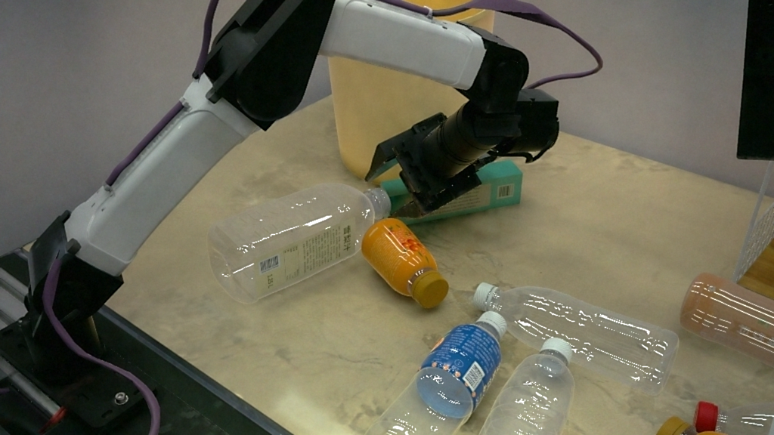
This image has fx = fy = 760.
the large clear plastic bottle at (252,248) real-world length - 234 mm
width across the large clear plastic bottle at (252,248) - 99 mm
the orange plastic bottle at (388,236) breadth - 59 mm
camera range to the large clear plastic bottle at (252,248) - 832 mm
